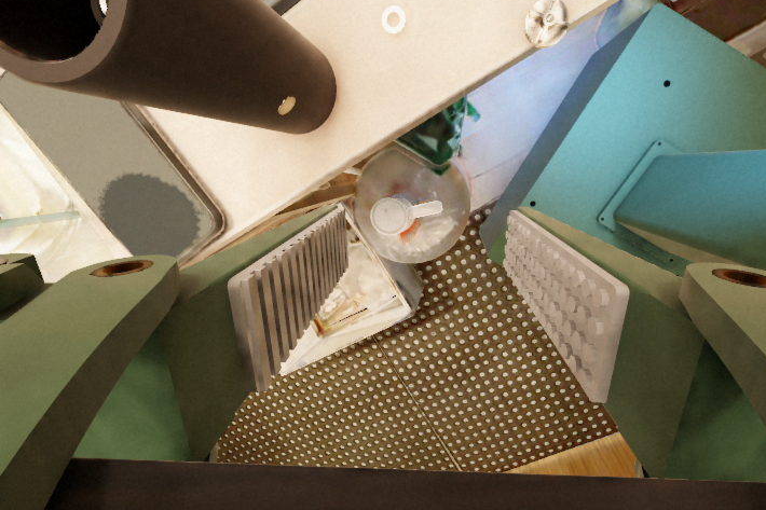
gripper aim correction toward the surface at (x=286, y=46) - Left: 57 millimetres and up: 70 millimetres.
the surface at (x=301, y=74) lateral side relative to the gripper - Left.
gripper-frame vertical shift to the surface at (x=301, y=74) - Up: 63 millimetres.
